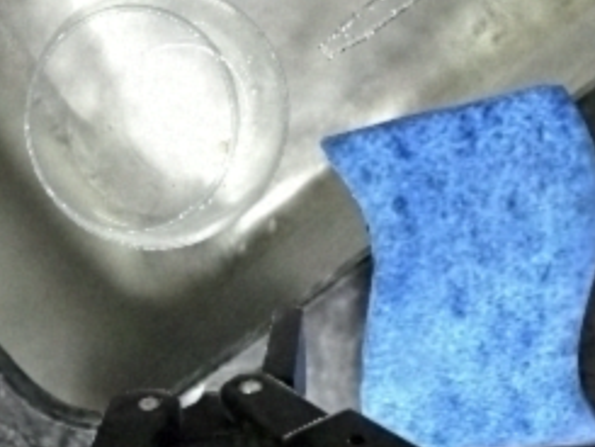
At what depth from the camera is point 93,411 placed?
0.765 feet

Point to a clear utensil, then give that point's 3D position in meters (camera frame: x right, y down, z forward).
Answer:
(360, 18), at (0.031, -0.105, 0.308)

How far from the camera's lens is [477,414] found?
0.592ft

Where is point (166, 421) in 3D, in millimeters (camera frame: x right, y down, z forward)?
(-23, 34, 103)

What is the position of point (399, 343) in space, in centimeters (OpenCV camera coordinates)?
(2.9, 3.5, 17.6)

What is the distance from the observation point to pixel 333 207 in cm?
29.8

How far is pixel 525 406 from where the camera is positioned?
0.585 feet

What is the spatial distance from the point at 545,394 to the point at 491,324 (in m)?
0.031

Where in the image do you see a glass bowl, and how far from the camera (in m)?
[195,146], 0.330 m

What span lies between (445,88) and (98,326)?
208mm

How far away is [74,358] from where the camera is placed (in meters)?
0.263

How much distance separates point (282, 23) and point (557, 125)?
195 mm

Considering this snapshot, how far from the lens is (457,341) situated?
174 mm

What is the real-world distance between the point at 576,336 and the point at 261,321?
0.108 metres

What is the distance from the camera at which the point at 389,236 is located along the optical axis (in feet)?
0.551

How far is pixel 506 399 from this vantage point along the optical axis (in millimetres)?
178
